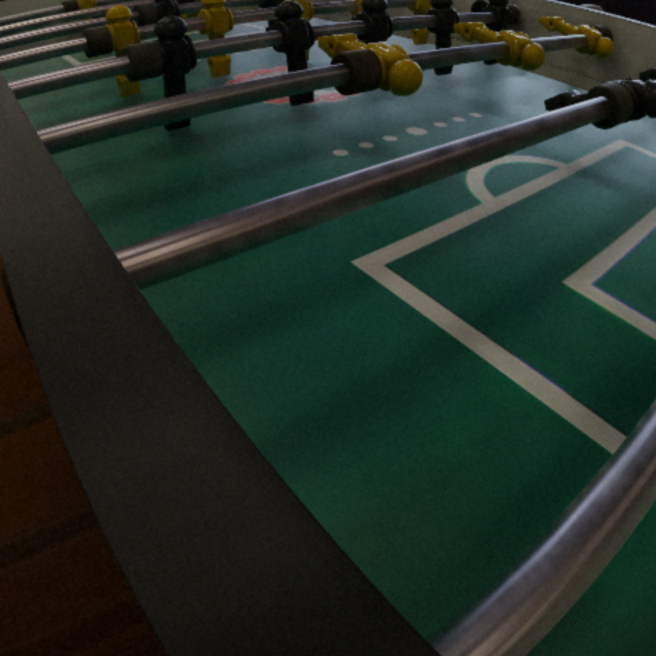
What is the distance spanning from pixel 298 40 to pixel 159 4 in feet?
1.017

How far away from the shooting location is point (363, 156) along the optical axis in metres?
0.427

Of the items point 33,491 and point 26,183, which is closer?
point 26,183

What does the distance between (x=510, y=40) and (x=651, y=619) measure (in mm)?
481

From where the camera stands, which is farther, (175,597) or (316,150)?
(316,150)

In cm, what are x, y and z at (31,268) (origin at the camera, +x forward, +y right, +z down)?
(11.0, -6.8, -1.2)

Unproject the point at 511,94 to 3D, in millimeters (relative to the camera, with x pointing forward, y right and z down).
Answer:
(588, 230, -273)

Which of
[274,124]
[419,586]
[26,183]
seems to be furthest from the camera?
[274,124]

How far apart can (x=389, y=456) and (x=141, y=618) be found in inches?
32.16

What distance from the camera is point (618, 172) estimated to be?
423mm

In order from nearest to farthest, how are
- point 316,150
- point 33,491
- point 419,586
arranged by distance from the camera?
point 419,586
point 316,150
point 33,491

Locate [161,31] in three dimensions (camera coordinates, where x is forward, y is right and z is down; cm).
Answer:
(38.4, -13.6, -24.4)

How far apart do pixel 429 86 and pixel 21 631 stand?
1061mm

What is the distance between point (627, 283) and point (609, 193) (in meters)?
0.129

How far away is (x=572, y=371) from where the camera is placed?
24.5cm

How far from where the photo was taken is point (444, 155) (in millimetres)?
234

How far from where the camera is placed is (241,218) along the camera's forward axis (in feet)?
0.605

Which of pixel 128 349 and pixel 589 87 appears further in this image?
pixel 589 87

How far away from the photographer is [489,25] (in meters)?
0.638

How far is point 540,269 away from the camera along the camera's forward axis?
12.16 inches

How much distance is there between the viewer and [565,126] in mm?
290

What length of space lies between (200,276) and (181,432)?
0.740ft

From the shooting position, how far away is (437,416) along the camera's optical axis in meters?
0.226
